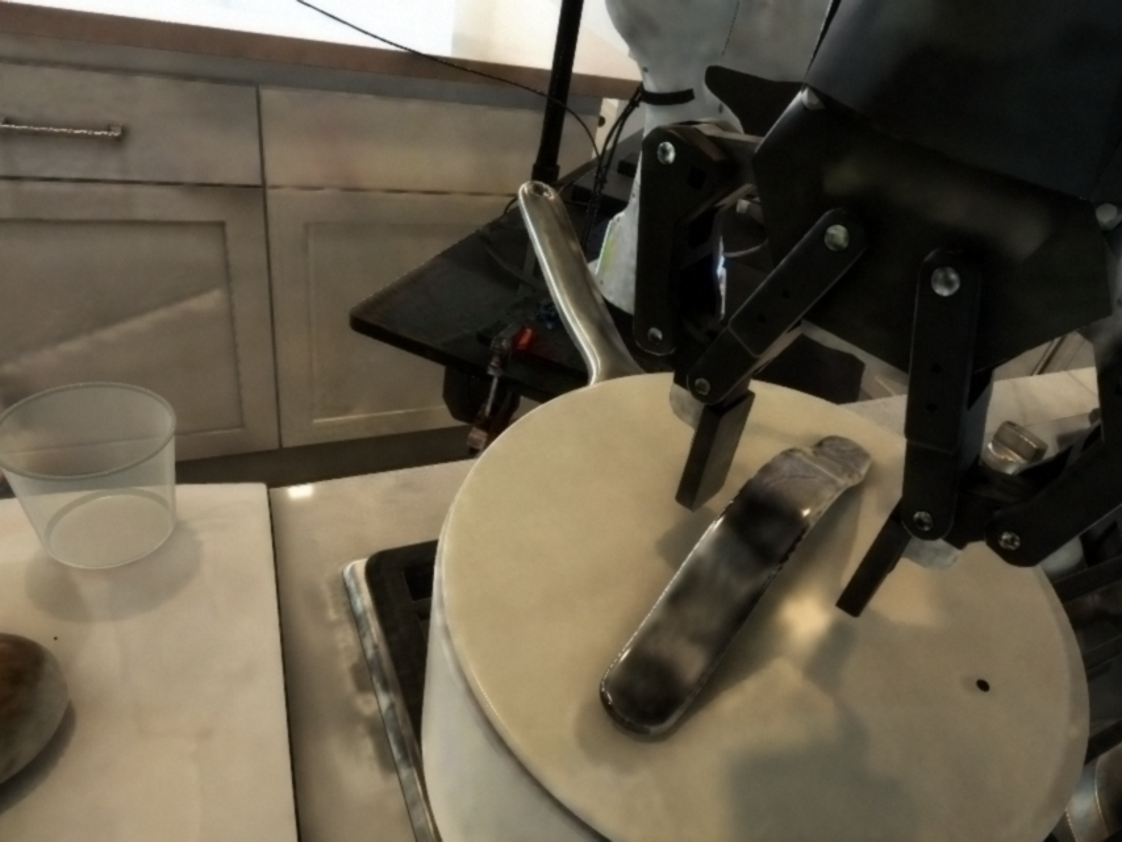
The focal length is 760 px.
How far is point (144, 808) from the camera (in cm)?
28.4
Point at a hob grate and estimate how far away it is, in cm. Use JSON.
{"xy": [1106, 563], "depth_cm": 48.8}
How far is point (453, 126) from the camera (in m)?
1.334
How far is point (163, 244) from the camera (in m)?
1.239
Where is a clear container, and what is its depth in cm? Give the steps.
Location: (125, 504)
Opposite edges: (81, 383), (81, 568)
Apparent span = 568 - 383 = 185 px
Actual span ≈ 8.6 cm
Depth = focal length × actual span / apparent span = 760 × 8.6 / 185 = 35.3 cm
